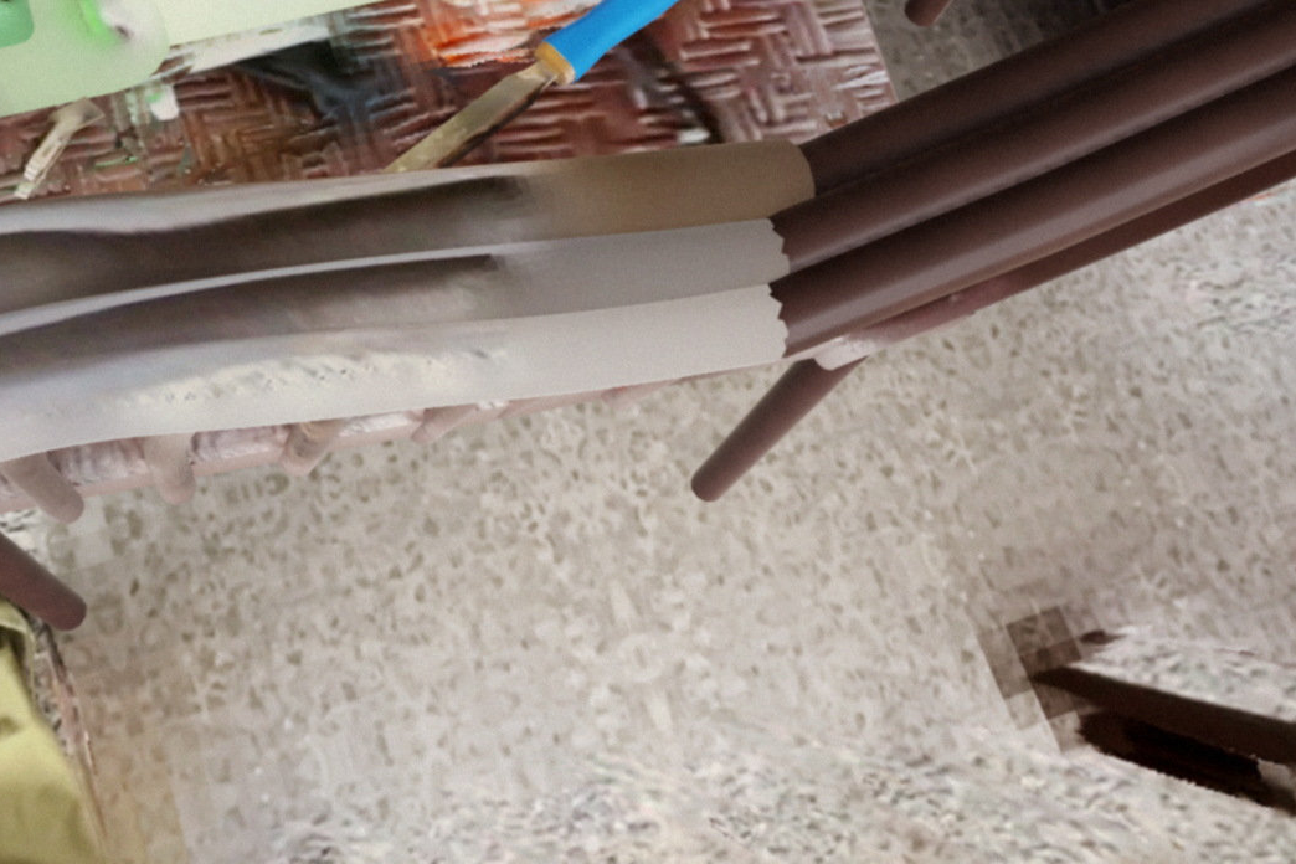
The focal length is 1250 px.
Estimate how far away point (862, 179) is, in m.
0.311
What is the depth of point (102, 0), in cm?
51.5
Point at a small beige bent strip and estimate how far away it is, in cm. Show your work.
Position in the image: (78, 116)
Edges: (27, 165), (91, 101)
Size in pixels = √((91 − 27)² + (165 − 101)²) = 91 px
Actual size ≈ 4.0 cm
Distance = focal length × actual size / size in pixels = 1250 × 4.0 / 91 = 54.9 cm
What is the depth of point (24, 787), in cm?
77.6
